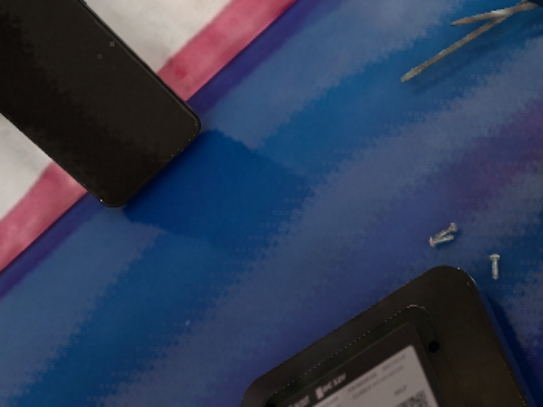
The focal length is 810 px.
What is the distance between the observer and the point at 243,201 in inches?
16.90

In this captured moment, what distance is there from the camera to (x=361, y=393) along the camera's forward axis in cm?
29.5

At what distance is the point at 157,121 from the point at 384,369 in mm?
236

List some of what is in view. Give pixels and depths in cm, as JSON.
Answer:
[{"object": "black phone", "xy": [16, 8], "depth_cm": 44.9}]

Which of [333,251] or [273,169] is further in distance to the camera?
[273,169]

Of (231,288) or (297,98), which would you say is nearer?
(231,288)

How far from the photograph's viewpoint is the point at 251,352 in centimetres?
37.3

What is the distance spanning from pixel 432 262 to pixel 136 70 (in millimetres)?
218

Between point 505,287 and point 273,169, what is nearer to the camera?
point 505,287

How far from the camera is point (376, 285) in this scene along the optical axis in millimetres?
346

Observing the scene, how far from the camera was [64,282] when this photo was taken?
0.497m

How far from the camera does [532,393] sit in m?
0.278

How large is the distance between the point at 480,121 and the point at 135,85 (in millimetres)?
206

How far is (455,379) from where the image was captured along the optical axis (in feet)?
0.895

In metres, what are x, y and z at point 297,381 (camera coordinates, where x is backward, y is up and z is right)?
(-0.315, -0.069, 0.010)

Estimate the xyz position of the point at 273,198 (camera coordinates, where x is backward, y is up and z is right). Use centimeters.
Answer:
(-41.6, 0.2, 0.1)

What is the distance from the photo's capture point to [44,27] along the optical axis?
453 millimetres

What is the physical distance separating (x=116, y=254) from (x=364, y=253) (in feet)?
0.580
